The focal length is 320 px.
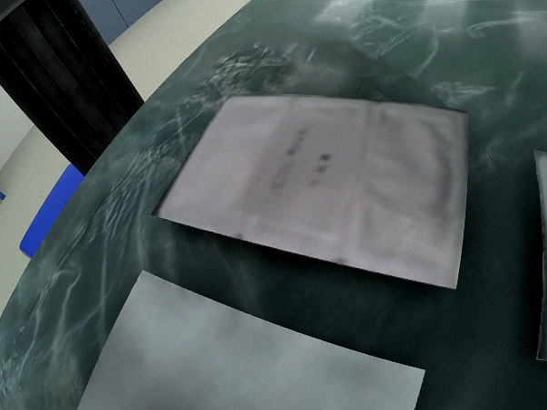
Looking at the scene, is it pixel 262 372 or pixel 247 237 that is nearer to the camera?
pixel 262 372

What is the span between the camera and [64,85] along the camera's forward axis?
232 mm

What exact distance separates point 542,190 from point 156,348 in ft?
0.360

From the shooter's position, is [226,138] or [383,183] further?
[226,138]

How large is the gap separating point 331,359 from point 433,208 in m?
0.043

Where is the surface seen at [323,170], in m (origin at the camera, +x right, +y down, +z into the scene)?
(0.014, -0.010, 0.089)

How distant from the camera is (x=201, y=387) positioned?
65 mm

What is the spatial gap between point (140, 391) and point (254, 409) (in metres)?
0.031

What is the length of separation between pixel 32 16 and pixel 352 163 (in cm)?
28.8

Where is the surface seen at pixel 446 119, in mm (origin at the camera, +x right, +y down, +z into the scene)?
(53, -27, 88)

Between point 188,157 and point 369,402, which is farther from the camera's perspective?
point 188,157

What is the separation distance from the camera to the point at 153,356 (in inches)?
2.85

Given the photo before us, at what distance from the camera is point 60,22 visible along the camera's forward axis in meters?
0.201

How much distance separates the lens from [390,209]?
76 mm

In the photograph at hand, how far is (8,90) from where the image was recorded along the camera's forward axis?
0.681 ft

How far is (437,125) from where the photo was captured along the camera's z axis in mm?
87

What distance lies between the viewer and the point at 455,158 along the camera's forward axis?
0.079 meters
